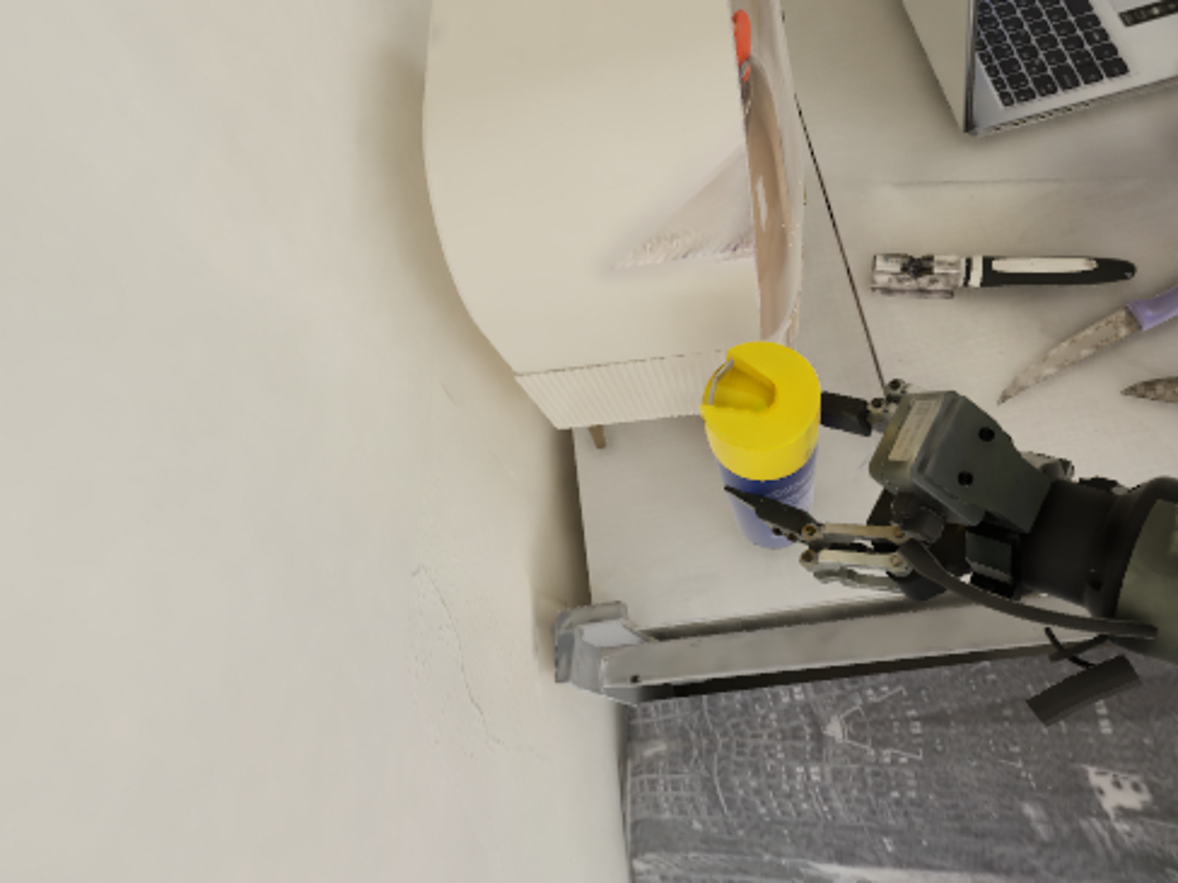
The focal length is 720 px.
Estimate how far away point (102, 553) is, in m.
0.20
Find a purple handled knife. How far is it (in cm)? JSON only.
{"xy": [1085, 343], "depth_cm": 56.4}
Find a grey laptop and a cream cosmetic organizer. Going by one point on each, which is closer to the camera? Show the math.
Grey laptop: pixel (981, 10), depth ≈ 68.3 cm
Cream cosmetic organizer: pixel (599, 244), depth ≈ 37.1 cm
Depths: 37.1 < 68.3
Closer: cream cosmetic organizer
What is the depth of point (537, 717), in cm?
49.7
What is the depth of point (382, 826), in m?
0.30
